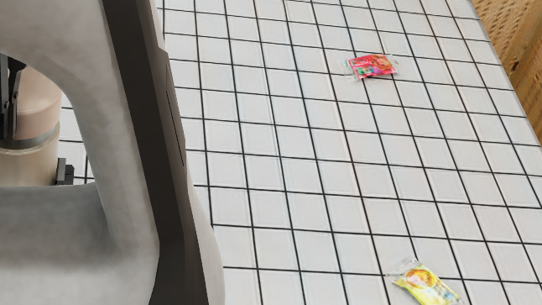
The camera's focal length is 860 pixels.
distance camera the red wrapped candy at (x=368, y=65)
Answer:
~99.8 cm
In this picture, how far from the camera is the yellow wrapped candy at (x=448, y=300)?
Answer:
~77.2 cm
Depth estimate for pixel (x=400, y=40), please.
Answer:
~106.3 cm
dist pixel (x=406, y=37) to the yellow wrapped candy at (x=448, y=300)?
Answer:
~40.5 cm
